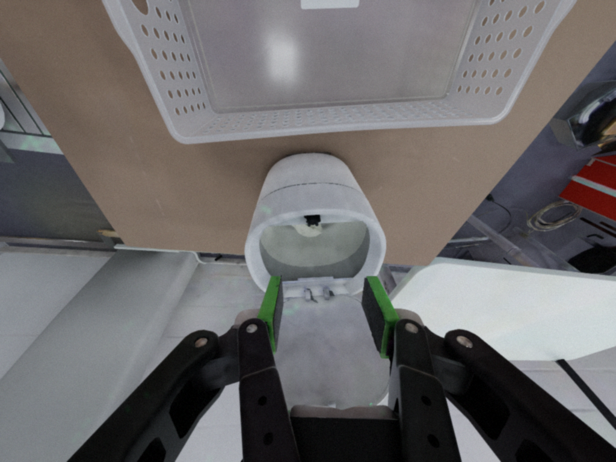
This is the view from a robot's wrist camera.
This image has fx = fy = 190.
At what distance from the camera does the white plastic basket at (410, 49) appear? Give it in millimetres.
Answer:
190
What's the camera's distance to point (458, 49)? Give it in millimetres.
Answer:
190
Please give distance of the white plastic basket at (410, 49) from point (337, 15). Give it in millimetres.
Answer:
78
i need the depth for point (331, 403)
Give it in millimetres.
Answer:
128
Which is more close to camera, point (526, 302) or point (421, 195)?
Answer:
point (421, 195)
Find the depth of point (93, 359). Give it in millimetres.
Answer:
927
Using depth, how far is point (406, 219) from point (458, 49)? Give it in millimetres.
Answer:
215
Could you estimate how far point (406, 219) is from the camera? Give it in millimetres.
Answer:
331
